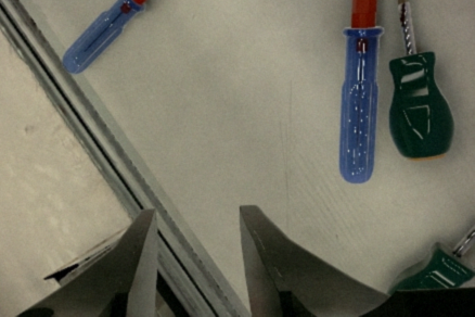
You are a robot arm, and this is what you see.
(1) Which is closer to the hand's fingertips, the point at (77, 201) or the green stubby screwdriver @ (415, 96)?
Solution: The green stubby screwdriver @ (415, 96) is the nearer one.
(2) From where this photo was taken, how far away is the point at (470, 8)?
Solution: About 26.1cm from the camera.
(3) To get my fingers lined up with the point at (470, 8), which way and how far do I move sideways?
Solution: For the point at (470, 8): 16.0cm to the right.
